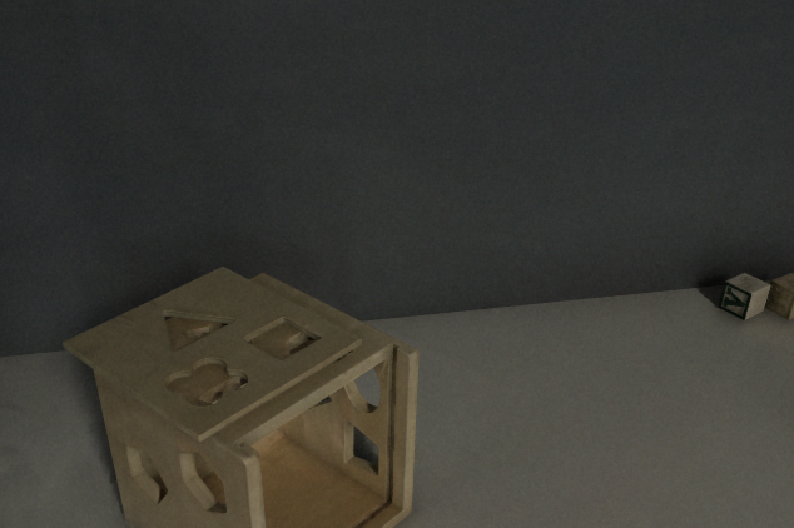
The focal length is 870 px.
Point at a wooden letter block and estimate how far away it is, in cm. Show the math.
Pixel: (748, 294)
Endpoints: (723, 285), (765, 306)
Size in the image = √((765 − 723)² + (306 − 285)²) = 47 px
True size ≈ 4.6 cm
Depth = focal length × true size ÷ size in the image = 870 × 4.6 ÷ 47 = 85.1 cm
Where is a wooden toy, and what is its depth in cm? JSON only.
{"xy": [254, 310], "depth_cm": 55.6}
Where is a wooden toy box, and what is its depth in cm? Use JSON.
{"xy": [211, 506], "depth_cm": 50.5}
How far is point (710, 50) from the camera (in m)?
0.729
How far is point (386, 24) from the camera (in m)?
0.666
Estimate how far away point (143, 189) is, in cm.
70.3
